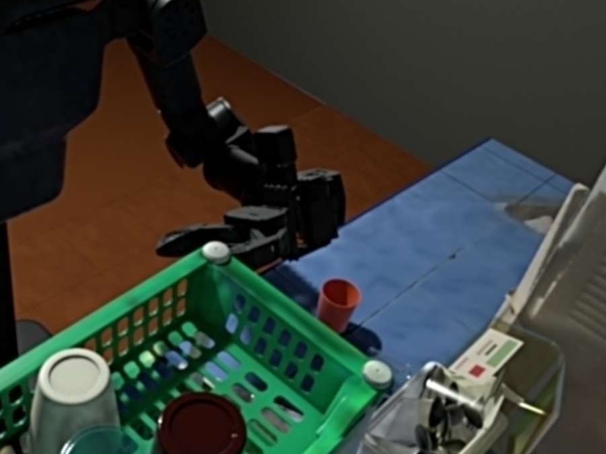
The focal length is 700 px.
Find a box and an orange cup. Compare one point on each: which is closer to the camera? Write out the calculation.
Box: at (494, 378), depth ≈ 86.5 cm
Orange cup: at (347, 299), depth ≈ 126.5 cm
Depths: 86.5 < 126.5
Answer: box
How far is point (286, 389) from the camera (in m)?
0.630
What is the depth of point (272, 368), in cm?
64.0
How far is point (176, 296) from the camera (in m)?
0.651
